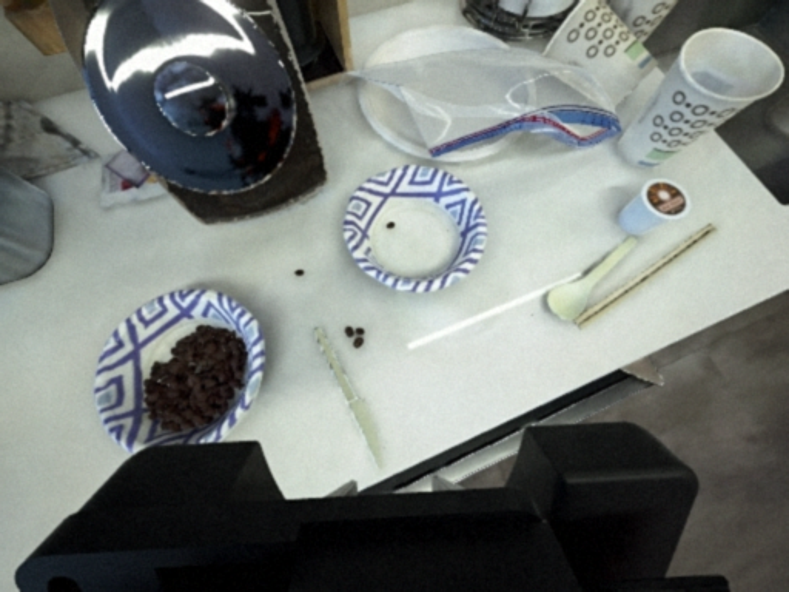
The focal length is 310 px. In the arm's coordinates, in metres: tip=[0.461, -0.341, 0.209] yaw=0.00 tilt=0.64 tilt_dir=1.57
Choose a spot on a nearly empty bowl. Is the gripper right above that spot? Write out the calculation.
Nearly empty bowl: at (439, 202)
Spot straight below the gripper: (392, 439)
Offset right in the picture ≈ 0.068 m
Offset up in the picture ≈ 0.253 m
Picture right, in the arm's axes = (cos(yaw), sin(yaw)) = (cos(0.00), sin(0.00)) = (1.000, 0.000)
Picture up, in the arm's axes = (-sin(yaw), cos(yaw)) = (0.000, 1.000)
Move = offset right × picture right + offset up × picture up = 0.068 × (1.000, 0.000) + 0.253 × (0.000, 1.000) = (0.068, 0.253) m
Target = tip + move = (0.461, -0.341) + (0.068, 0.253) = (0.529, -0.088) m
Distance to move = √(0.068² + 0.253²) = 0.262 m
Lined up (within 0.02 m)? 0.262 ≥ 0.02, so no
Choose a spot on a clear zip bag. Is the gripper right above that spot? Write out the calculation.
Clear zip bag: at (463, 99)
Spot straight below the gripper: (392, 439)
Offset right in the picture ≈ 0.090 m
Offset up in the picture ≈ 0.331 m
Picture right, in the arm's axes = (cos(yaw), sin(yaw)) = (cos(0.00), sin(0.00)) = (1.000, 0.000)
Picture up, in the arm's axes = (-sin(yaw), cos(yaw)) = (0.000, 1.000)
Move = offset right × picture right + offset up × picture up = 0.090 × (1.000, 0.000) + 0.331 × (0.000, 1.000) = (0.090, 0.331) m
Target = tip + move = (0.461, -0.341) + (0.090, 0.331) = (0.551, -0.010) m
Distance to move = √(0.090² + 0.331²) = 0.343 m
Lined up (within 0.02 m)? 0.343 ≥ 0.02, so no
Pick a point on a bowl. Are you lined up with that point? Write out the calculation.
Bowl: at (141, 338)
Spot straight below the gripper: (392, 439)
Offset right in the picture ≈ -0.239 m
Offset up in the picture ≈ 0.105 m
Picture right, in the arm's axes = (cos(yaw), sin(yaw)) = (cos(0.00), sin(0.00)) = (1.000, 0.000)
Picture up, in the arm's axes = (-sin(yaw), cos(yaw)) = (0.000, 1.000)
Move = offset right × picture right + offset up × picture up = -0.239 × (1.000, 0.000) + 0.105 × (0.000, 1.000) = (-0.239, 0.105) m
Target = tip + move = (0.461, -0.341) + (-0.239, 0.105) = (0.222, -0.236) m
Distance to move = √((-0.239)² + 0.105²) = 0.261 m
Lined up (within 0.02 m)? 0.261 ≥ 0.02, so no
